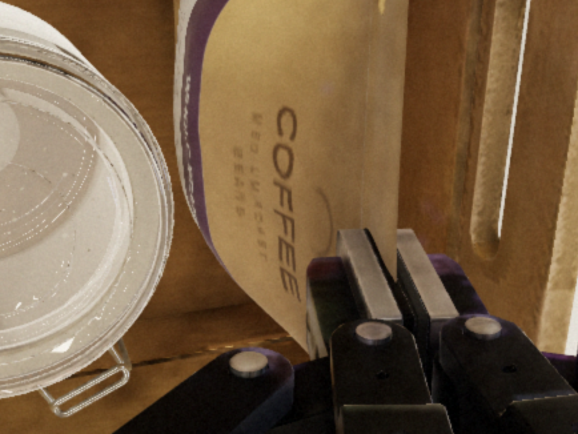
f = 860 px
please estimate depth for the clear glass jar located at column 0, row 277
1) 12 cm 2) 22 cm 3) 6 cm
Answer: 2
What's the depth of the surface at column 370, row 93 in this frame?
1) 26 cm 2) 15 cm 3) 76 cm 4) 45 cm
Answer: 2
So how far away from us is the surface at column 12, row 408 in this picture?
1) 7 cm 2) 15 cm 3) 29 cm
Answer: 3
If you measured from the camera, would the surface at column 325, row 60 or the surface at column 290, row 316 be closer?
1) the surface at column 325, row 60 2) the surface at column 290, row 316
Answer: 1
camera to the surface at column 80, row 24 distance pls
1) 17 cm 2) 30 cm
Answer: 2
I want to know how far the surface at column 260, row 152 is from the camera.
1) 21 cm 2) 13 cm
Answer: 1
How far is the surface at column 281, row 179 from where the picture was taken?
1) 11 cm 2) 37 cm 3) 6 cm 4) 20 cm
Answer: 4
